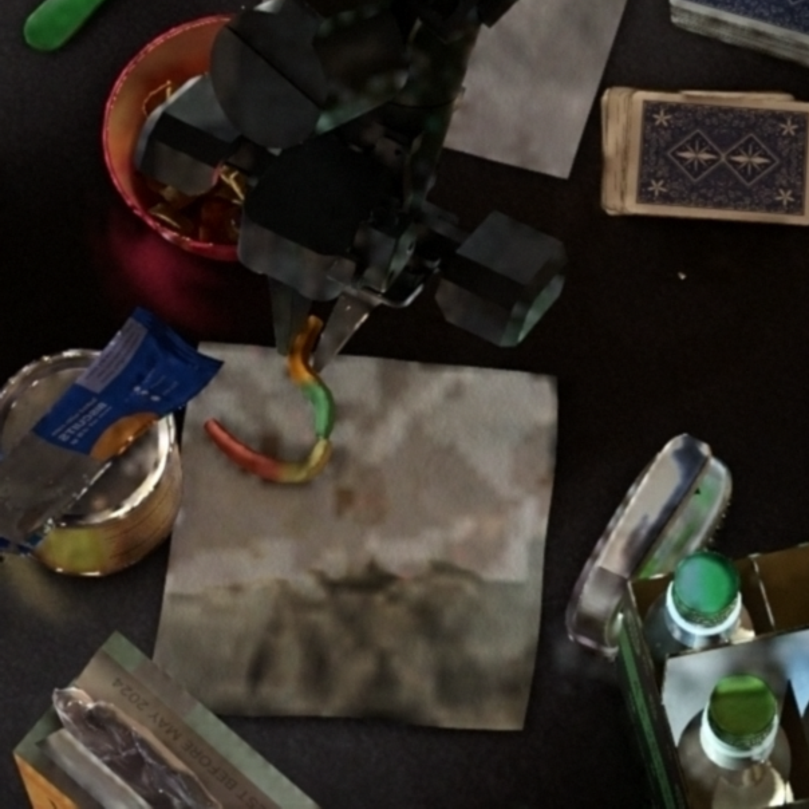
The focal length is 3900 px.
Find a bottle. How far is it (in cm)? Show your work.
Pixel: (754, 701)
Opposite edges: (742, 674), (742, 747)
Apparent size = 747 − 674 = 73 px
Real size ≈ 2.9 cm
Depth = focal length × real size / apparent size = 3900 × 2.9 / 73 = 154.9 cm
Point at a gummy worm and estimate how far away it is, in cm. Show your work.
Pixel: (300, 360)
Opposite edges: (302, 327), (320, 439)
Apparent size = √((320 − 302)² + (439 − 327)²) = 113 px
Real size ≈ 5.2 cm
Depth = focal length × real size / apparent size = 3900 × 5.2 / 113 = 179.5 cm
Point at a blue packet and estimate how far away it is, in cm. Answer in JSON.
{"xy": [121, 410], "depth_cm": 169.5}
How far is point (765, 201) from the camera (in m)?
1.816
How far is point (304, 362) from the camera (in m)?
1.724
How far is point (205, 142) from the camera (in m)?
1.666
